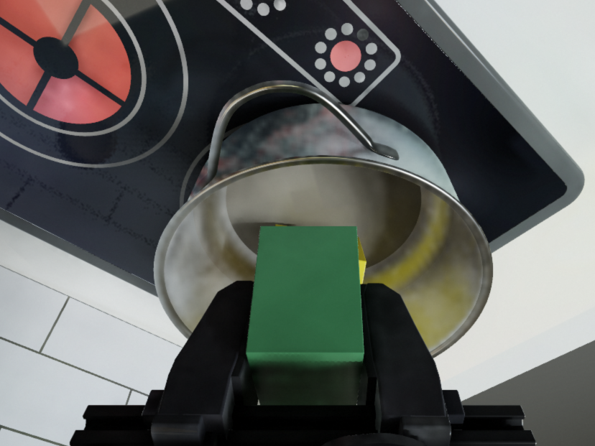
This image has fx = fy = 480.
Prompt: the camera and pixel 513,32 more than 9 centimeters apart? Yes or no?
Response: Yes

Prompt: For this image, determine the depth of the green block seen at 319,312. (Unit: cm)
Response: 11.0 centimeters

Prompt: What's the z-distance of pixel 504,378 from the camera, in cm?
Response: 30.4 centimeters

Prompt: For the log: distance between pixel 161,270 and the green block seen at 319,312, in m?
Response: 0.077 meters

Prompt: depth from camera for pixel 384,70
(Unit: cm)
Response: 17.1 centimeters

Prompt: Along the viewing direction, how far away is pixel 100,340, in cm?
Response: 26.2 centimeters

